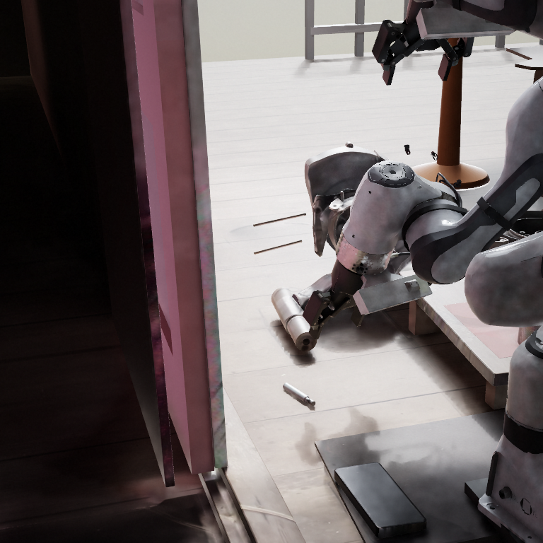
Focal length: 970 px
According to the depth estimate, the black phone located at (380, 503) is one hundred thirty-seven centimetres from the camera.
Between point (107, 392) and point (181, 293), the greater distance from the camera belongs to point (107, 392).
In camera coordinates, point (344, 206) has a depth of one hundred ninety-seven centimetres.
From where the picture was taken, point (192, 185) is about one hundred twenty-six centimetres away.
